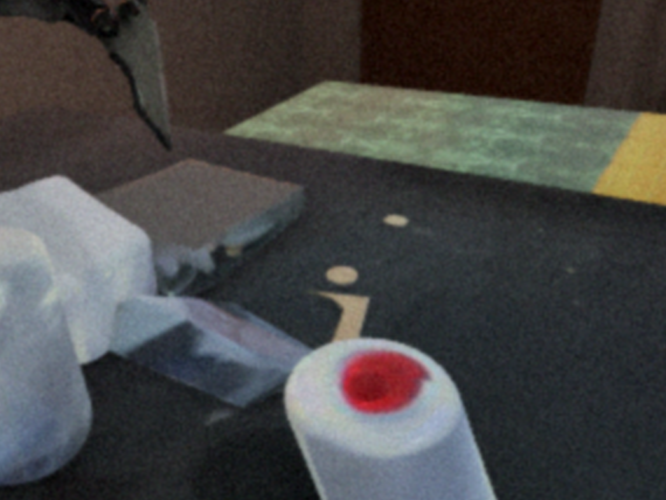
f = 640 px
How far are the white roll at (403, 440) and the beige scrap at (349, 304) from each other? Round it. Use a full sentence.
Answer: The estimated distance from the beige scrap at (349, 304) to the white roll at (403, 440) is 6 inches.
distance from camera to the crumpled wrapper at (211, 363)? Round it. Use a full sentence.
Answer: In this image, the depth of the crumpled wrapper at (211, 363) is roughly 11 inches.
From this vantage point, how far off is the white roll at (403, 440)? Round it. Use a full sentence.
Answer: The camera's distance to the white roll at (403, 440) comes out to 7 inches.
camera to the point at (529, 176) longer than camera to the point at (368, 185)? (yes/no)
Answer: Yes
